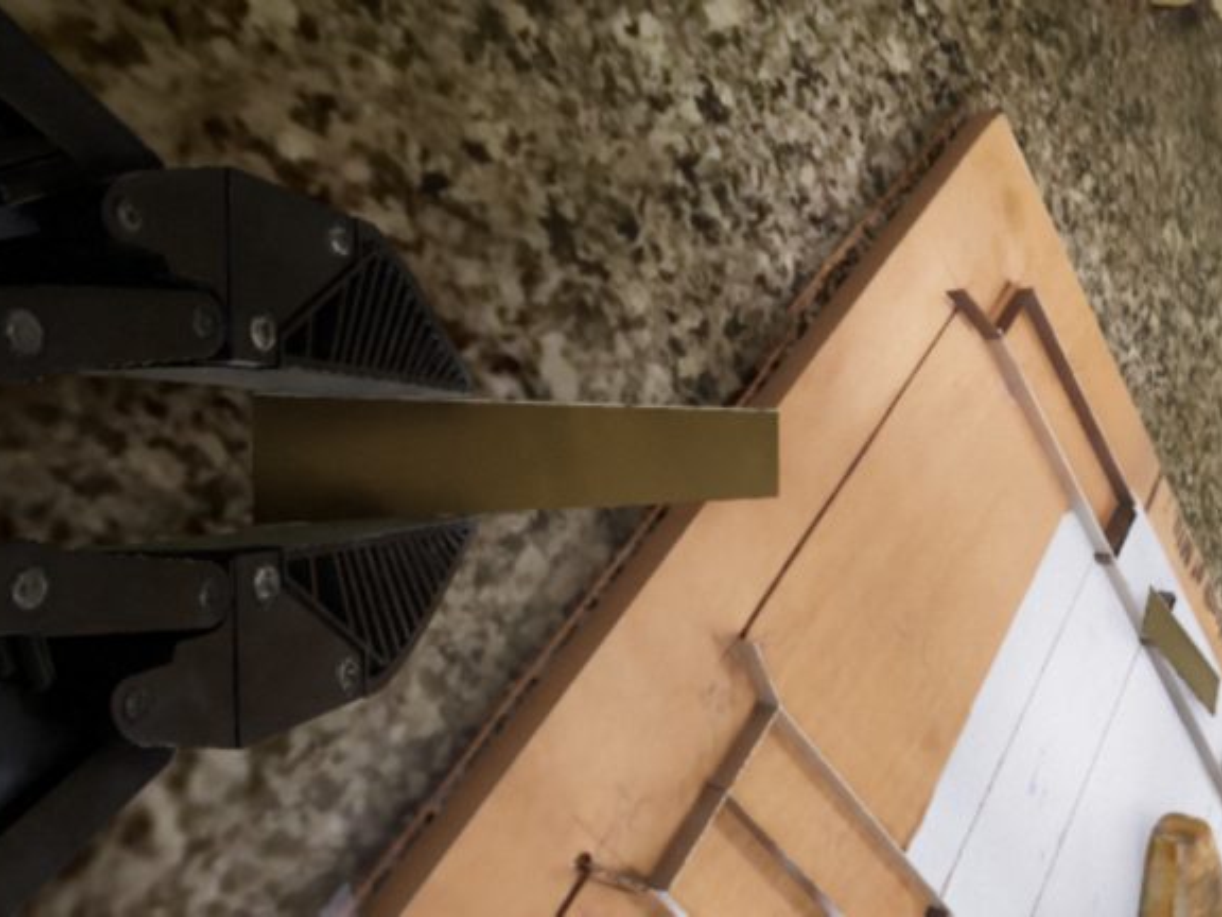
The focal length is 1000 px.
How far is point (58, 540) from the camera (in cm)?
20.5
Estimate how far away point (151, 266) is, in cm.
11.2
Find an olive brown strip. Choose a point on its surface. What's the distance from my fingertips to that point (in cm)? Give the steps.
Where the fingertips would meet: pixel (410, 457), depth ≈ 19.5 cm
Olive brown strip: pixel (321, 476), depth ≈ 18.7 cm
Forward = object depth - fingertip depth = 18.7 - 19.5 = -0.8 cm
Right of the fingertips ≈ -1.4 cm
Down from the fingertips ≈ 0.4 cm
Straight-line distance = √(forward² + right² + down²) = √((-0.8)² + (-1.4)² + 0.4²) = 1.7 cm
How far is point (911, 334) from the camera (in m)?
0.378
